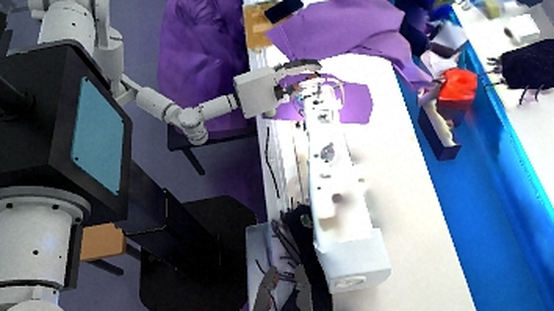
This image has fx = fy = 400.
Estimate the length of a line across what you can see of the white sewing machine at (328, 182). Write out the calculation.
Physical size ≈ 57.1 cm
Opposite edges: (299, 94), (364, 289)
Apparent size = sqrt((364 - 299)^2 + (289 - 94)^2) = 206 px
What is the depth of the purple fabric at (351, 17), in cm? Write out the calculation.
Physical size ≈ 43.4 cm
Opposite edges: (291, 43), (391, 1)
Apparent size = sqrt((391 - 291)^2 + (43 - 1)^2) = 108 px
Distance from the camera = focal length * physical size / apparent size = 400 * 43.4 / 108 = 160.7 cm
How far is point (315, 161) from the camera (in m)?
1.05
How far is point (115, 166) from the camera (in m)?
0.90
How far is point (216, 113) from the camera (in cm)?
123.2
